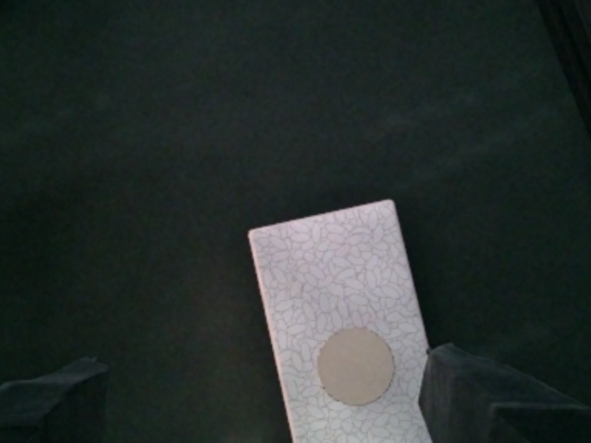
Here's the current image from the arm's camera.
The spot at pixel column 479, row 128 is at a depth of 20.4 cm.
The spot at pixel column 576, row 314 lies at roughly 19.9 cm from the camera.
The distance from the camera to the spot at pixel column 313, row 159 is 20.3 cm.
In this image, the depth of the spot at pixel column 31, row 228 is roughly 20.0 cm.
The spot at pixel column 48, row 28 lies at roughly 20.6 cm from the camera.
